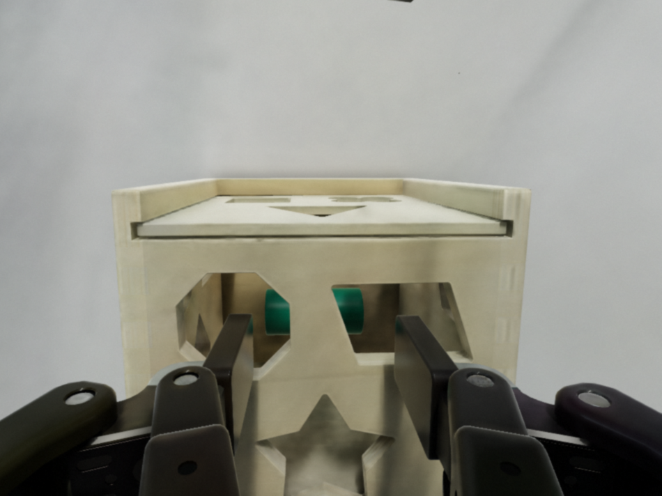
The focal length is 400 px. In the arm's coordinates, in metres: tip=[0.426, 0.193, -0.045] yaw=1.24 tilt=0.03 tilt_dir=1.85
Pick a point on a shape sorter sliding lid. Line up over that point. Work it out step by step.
Shape sorter sliding lid: pixel (296, 207)
Going straight down, the gripper lands at: (320, 327)
Gap right in the image: about -0.007 m
Gap up in the image: about 0.037 m
Image right, in the arm's axes = (cos(yaw), sin(yaw)) = (cos(1.24), sin(1.24)) = (0.325, 0.946)
Image up, in the arm's axes = (-sin(yaw), cos(yaw)) = (-0.946, 0.325)
Move = gap right * image right + gap up * image up = -0.007 * (0.325, 0.946) + 0.037 * (-0.946, 0.325) = (-0.037, 0.005) m
Target = tip + move = (0.426, 0.193) + (-0.037, 0.005) = (0.389, 0.198) m
Length of the move = sqrt((-0.037)^2 + 0.005^2) = 0.037 m
Lined up already (within 0.02 m)? 0.037 >= 0.02, so no
